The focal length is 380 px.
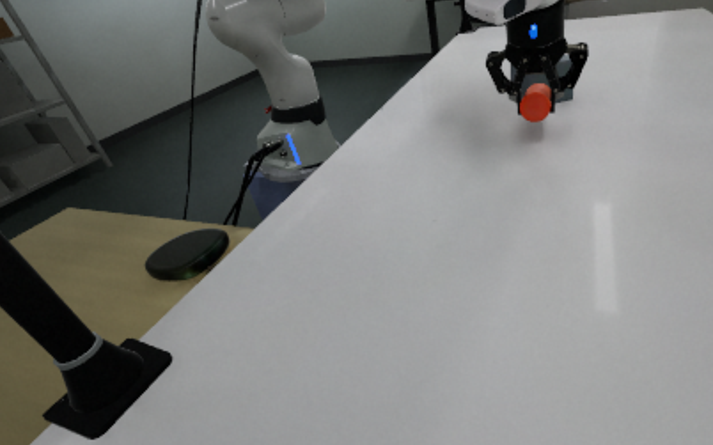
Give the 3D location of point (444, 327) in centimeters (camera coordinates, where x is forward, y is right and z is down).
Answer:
(34.0, 8.4, 9.1)

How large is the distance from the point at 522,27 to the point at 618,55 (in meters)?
0.594

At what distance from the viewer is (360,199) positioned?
21.53 inches

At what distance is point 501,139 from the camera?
1.961 feet

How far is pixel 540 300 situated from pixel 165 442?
1.051ft

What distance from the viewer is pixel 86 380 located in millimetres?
358

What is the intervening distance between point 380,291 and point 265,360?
0.119 m

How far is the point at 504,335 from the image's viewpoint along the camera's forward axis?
0.316 meters

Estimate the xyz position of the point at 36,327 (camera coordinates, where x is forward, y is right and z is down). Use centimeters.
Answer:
(33.0, -22.3, 7.2)

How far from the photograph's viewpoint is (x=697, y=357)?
0.255m

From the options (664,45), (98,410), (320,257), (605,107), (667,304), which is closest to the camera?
(667,304)

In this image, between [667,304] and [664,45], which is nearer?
[667,304]

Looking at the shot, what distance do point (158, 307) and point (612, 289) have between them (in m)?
0.541

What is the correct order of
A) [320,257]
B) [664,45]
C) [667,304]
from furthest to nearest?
1. [664,45]
2. [320,257]
3. [667,304]

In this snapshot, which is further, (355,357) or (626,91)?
(626,91)

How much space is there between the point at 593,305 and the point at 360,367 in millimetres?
208

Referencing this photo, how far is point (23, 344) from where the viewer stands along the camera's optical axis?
1.872 feet

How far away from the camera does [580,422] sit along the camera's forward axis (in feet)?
0.818

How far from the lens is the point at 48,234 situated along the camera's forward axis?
81.7 centimetres

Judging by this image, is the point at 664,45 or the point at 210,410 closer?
the point at 210,410

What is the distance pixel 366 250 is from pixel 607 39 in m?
1.003

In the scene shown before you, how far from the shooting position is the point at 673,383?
248 mm

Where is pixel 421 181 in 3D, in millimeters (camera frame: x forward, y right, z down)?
(548, 103, -62)
